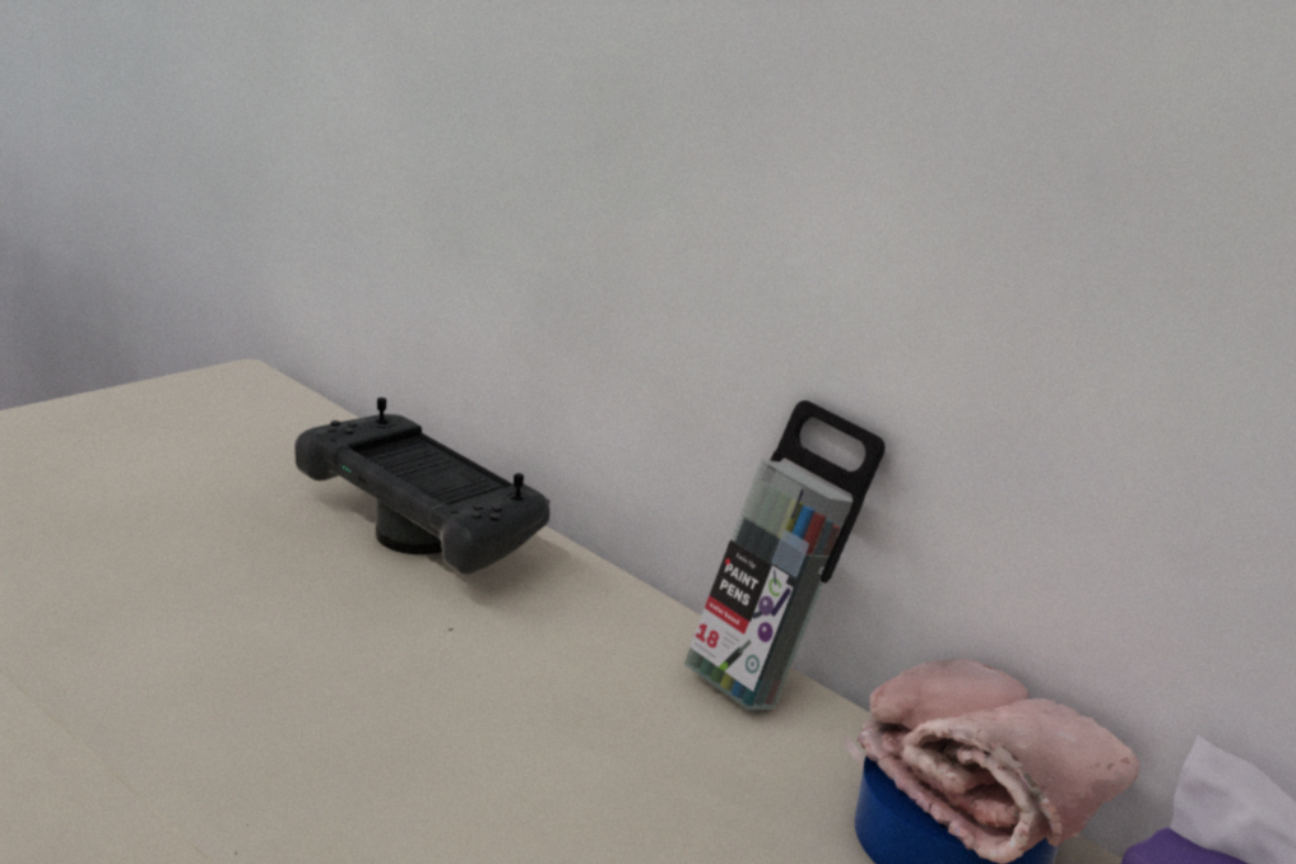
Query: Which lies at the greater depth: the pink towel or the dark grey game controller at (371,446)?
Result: The dark grey game controller.
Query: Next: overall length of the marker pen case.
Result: 19.5 centimeters.
